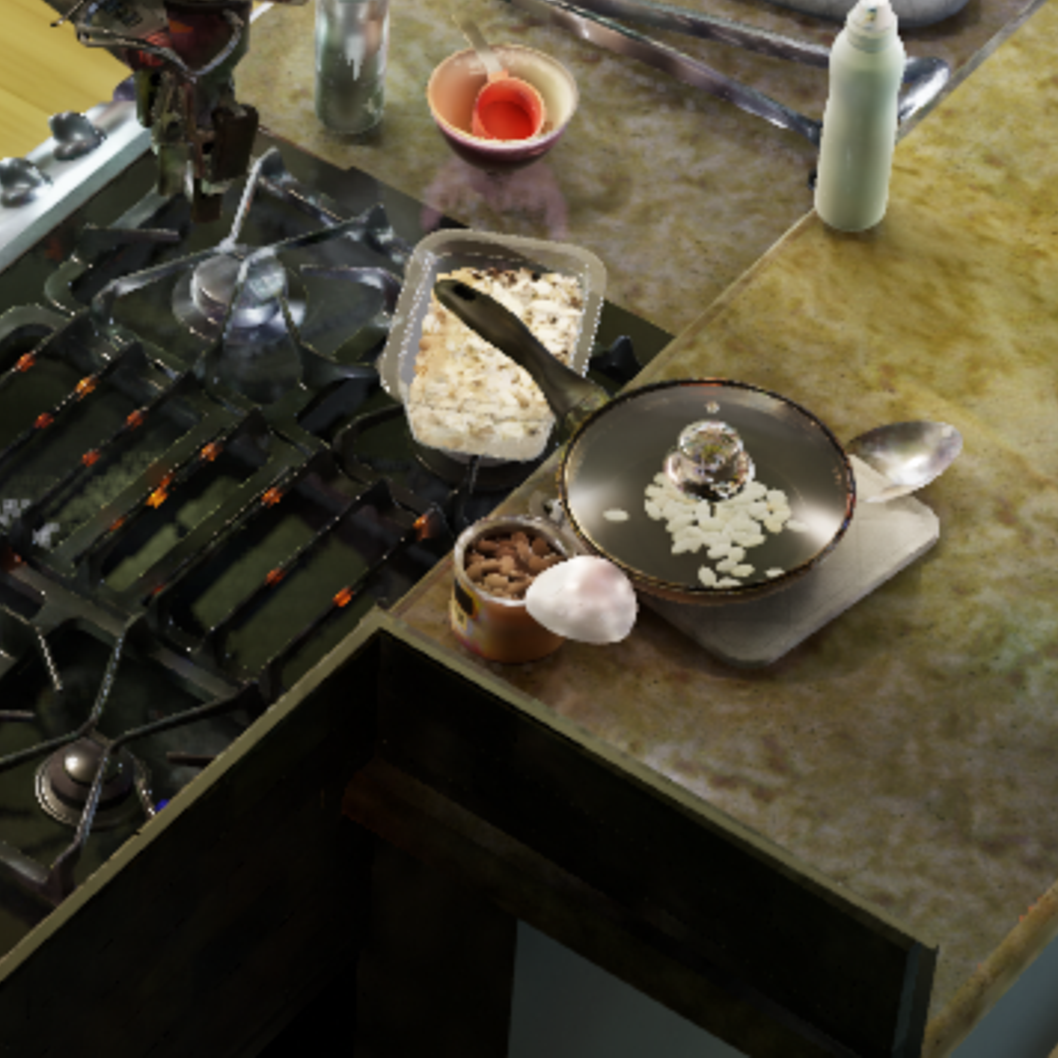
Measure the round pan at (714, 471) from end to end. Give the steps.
Actual size: about 19.1 cm
Edge pixels: (565, 487), (849, 487)
Apparent size = 849 - 565 = 284 px
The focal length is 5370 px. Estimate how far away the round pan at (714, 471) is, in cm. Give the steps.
Depth = focal length * actual size / apparent size = 5370 * 19.1 / 284 = 361.2 cm
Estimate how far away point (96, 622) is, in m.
3.829
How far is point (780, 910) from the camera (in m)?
3.332
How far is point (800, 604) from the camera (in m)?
3.619
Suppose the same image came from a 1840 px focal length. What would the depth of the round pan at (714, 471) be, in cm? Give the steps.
Depth = focal length * actual size / apparent size = 1840 * 19.1 / 284 = 123.7 cm
